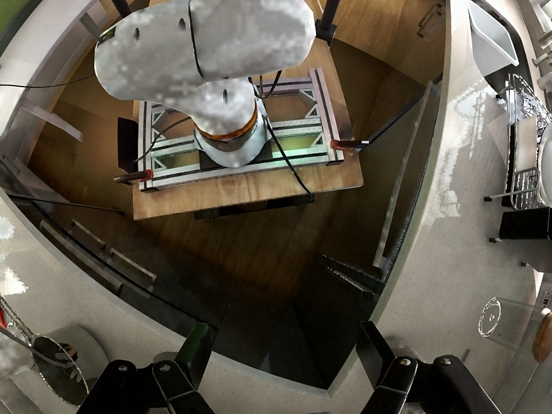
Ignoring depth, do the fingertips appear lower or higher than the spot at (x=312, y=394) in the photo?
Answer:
Higher
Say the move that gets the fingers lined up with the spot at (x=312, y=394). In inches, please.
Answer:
2.7 inches right; 12.7 inches down
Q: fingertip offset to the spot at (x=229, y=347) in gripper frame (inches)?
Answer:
4.4 inches left; 11.2 inches down; 13.0 inches forward
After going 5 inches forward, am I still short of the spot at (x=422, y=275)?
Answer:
Yep
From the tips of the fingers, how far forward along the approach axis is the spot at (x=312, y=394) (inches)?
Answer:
Approximately 8.6 inches
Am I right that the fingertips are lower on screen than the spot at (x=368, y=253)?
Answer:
Yep
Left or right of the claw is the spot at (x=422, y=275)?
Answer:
Right
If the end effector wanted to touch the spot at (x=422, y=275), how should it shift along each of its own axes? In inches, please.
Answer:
11.3 inches right; 3.5 inches down; 10.5 inches forward
